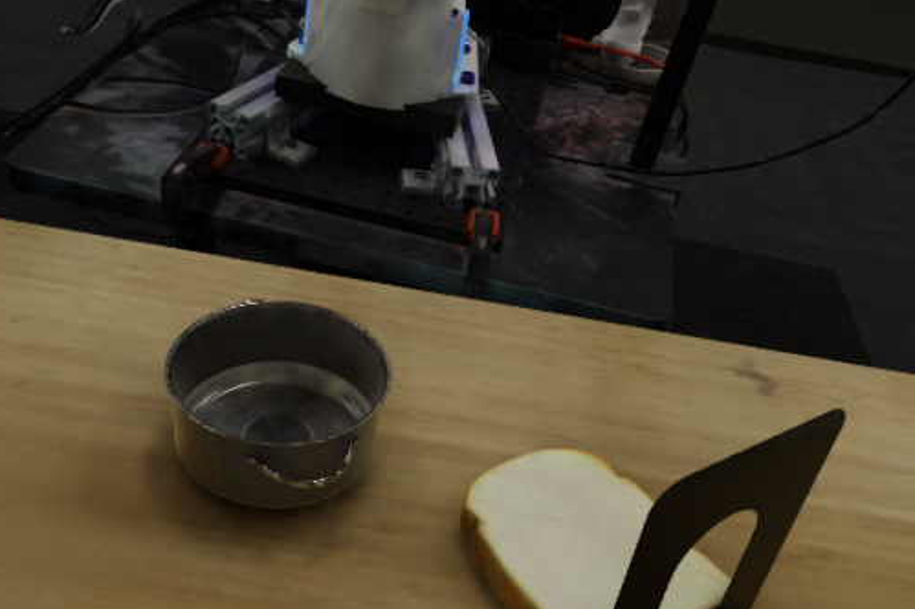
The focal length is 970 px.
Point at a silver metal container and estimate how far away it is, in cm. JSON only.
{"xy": [286, 435], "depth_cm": 56.3}
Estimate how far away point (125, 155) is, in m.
0.88
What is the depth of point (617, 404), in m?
0.63
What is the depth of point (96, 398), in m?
0.56
